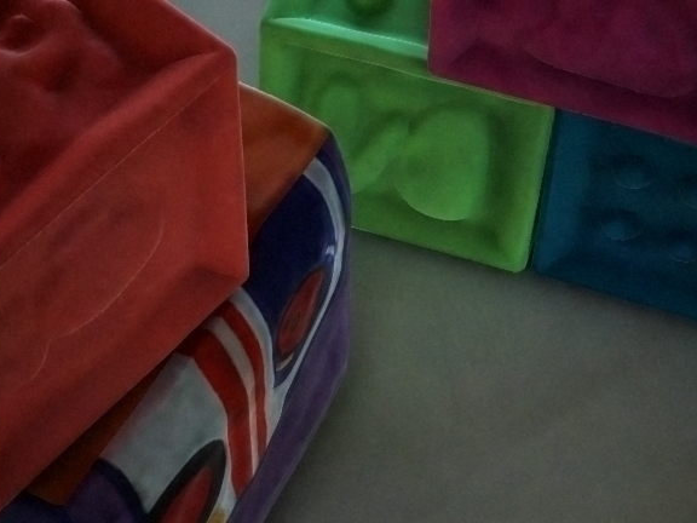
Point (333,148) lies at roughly 31.6cm from the camera.
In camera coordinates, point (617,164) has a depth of 36.6cm.
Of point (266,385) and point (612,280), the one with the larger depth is point (612,280).
